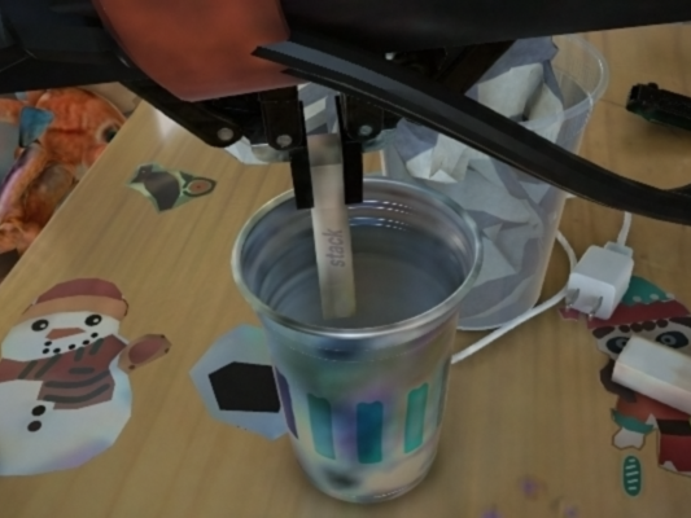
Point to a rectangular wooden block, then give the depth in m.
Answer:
[669,380], 0.380 m

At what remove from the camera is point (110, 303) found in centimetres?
46.4

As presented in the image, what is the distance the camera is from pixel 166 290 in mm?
470

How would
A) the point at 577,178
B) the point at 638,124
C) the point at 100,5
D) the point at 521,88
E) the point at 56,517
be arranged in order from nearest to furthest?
the point at 100,5, the point at 577,178, the point at 56,517, the point at 521,88, the point at 638,124

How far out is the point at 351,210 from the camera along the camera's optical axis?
342mm

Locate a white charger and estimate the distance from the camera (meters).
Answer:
(597,284), 0.421 meters

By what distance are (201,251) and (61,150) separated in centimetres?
90.9

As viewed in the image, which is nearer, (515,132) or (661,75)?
(515,132)

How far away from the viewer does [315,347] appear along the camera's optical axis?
0.277m

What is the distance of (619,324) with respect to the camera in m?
0.430

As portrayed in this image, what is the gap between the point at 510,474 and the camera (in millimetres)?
361

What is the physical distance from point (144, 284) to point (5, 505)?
15.7 cm

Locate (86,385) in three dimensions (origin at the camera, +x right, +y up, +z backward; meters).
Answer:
(-0.139, -0.068, -0.415)

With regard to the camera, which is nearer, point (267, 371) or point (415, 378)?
point (415, 378)

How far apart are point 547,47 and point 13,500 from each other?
1.117ft

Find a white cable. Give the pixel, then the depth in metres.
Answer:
(542,308), 0.424 metres

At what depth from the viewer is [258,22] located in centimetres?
9.3

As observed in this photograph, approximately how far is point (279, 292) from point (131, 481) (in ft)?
0.392

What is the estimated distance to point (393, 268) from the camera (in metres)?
0.354

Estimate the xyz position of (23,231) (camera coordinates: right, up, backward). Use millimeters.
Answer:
(-484, 42, -1161)
